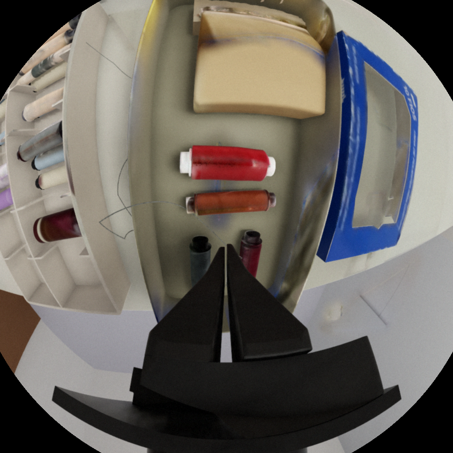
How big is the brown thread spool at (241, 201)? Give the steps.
Physical span ≈ 6.0 cm
Endpoints: (186, 205), (275, 199)
Span in the image = √((275 − 186)² + (205 − 199)²) = 89 px
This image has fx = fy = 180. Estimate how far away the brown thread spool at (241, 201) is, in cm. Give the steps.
Depth = focal length × physical span ÷ span in the image = 180 × 6.0 ÷ 89 = 12.1 cm
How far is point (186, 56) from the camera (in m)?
0.079
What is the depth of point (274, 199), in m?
0.118
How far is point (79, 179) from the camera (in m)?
0.076
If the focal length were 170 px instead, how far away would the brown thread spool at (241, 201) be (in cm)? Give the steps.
Depth = focal length × physical span ÷ span in the image = 170 × 6.0 ÷ 89 = 11.5 cm
